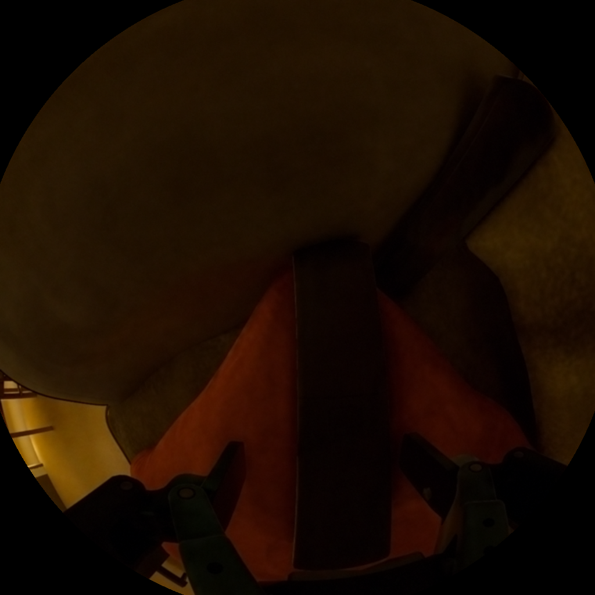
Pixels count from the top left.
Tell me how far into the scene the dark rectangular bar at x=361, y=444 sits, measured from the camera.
The depth is 9 centimetres.

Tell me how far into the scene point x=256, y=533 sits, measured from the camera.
The depth is 7 centimetres.

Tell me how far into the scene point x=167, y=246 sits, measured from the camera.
The depth is 8 centimetres.

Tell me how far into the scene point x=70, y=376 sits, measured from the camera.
The depth is 12 centimetres.

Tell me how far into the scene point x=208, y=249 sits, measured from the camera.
The depth is 9 centimetres.

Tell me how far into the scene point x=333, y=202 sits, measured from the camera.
The depth is 10 centimetres.

